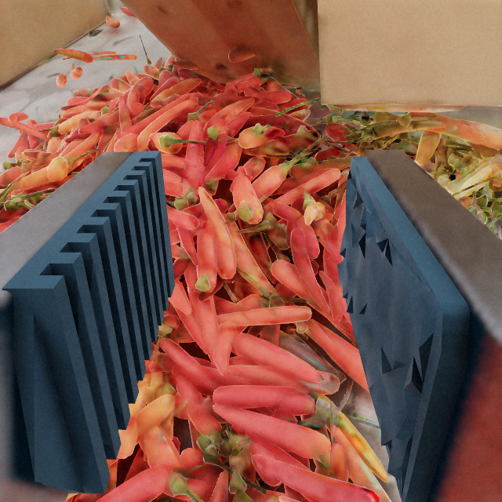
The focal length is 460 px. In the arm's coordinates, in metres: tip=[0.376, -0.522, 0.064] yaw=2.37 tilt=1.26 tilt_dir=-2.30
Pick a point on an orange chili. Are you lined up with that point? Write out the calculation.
Orange chili: at (377, 470)
Spot straight below the gripper: (315, 496)
Offset right in the image ≈ 0.024 m
Offset up in the image ≈ 0.012 m
Image right, in the arm's axes = (cos(yaw), sin(yaw)) = (cos(2.37), sin(2.37)) = (-0.717, 0.697)
Image up, in the arm's axes = (-sin(yaw), cos(yaw)) = (-0.697, -0.717)
Move = offset right × image right + offset up × image up = 0.024 × (-0.717, 0.697) + 0.012 × (-0.697, -0.717) = (-0.026, 0.008) m
New position = tip + move = (0.376, -0.522) + (-0.026, 0.008) = (0.350, -0.514) m
Distance to move = √((-0.026)² + 0.008²) = 0.027 m
Lined up (within 0.02 m)? 0.027 ≥ 0.02, so no
